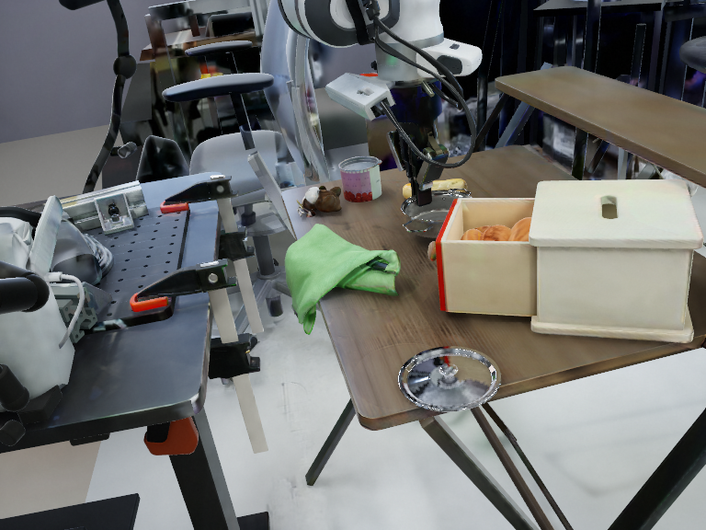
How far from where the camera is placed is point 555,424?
1531 mm

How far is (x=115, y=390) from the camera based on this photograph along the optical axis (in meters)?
0.565

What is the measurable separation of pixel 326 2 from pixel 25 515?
45.14 inches

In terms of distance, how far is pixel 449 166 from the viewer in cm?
71.1

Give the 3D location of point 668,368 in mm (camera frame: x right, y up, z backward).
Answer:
(803, -263, -1650)

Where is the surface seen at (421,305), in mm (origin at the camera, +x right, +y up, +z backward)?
(79, -46, -748)

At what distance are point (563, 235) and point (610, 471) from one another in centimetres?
97.1

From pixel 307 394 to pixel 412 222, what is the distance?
993 millimetres

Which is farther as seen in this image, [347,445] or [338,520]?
[347,445]

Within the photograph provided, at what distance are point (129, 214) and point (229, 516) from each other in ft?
1.571

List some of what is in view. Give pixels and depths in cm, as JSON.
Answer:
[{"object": "green cloth", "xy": [310, 275], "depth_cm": 82.1}, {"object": "metal pot lid", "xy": [453, 383], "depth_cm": 61.2}, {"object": "wooden box", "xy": [614, 230], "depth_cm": 61.1}]

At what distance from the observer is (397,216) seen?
0.977m

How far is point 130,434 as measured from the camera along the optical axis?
1699mm

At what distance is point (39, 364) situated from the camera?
541mm

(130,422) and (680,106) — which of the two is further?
(680,106)

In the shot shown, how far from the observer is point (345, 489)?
4.734ft

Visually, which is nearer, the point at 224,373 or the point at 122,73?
the point at 224,373

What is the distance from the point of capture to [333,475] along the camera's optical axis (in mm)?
1483
